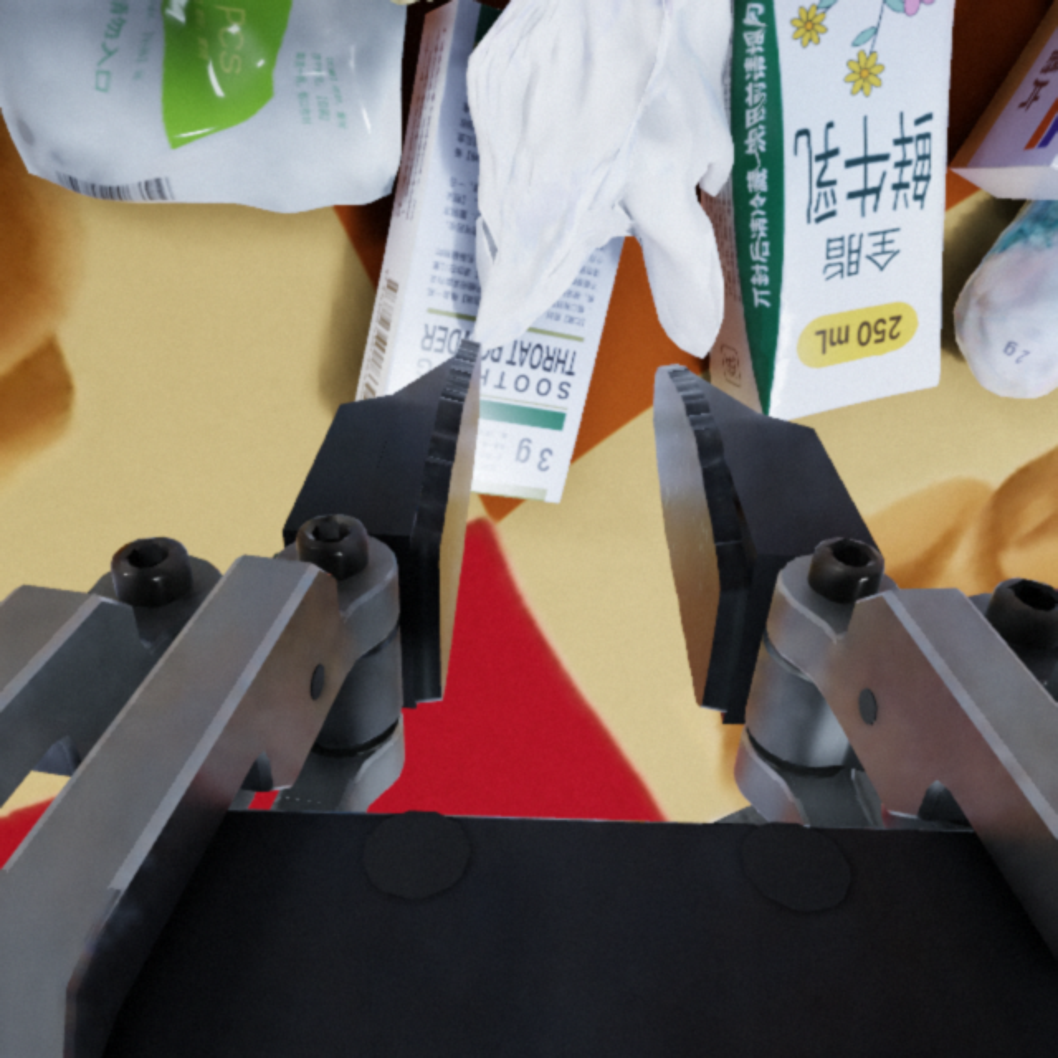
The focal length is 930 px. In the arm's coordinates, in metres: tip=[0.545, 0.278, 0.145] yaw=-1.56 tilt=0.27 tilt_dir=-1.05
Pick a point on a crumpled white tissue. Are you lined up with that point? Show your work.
Crumpled white tissue: pixel (567, 96)
Where the gripper would land: (472, 273)
Gap right in the image ≈ 0.012 m
Gap up in the image ≈ 0.038 m
Image right, in the arm's axes = (cos(yaw), sin(yaw)) = (cos(-1.56), sin(-1.56)) = (0.011, -1.000)
Image up, in the arm's axes = (-sin(yaw), cos(yaw)) = (1.000, 0.011)
Move = gap right · image right + gap up · image up = 0.012 · (0.011, -1.000) + 0.038 · (1.000, 0.011) = (0.038, -0.012) m
Goal = tip + move = (0.545, 0.278) + (0.038, -0.012) = (0.583, 0.266) m
Length of the move = √(0.038² + (-0.012)²) = 0.040 m
Lined up (within 0.02 m)? 0.040 ≥ 0.02, so no
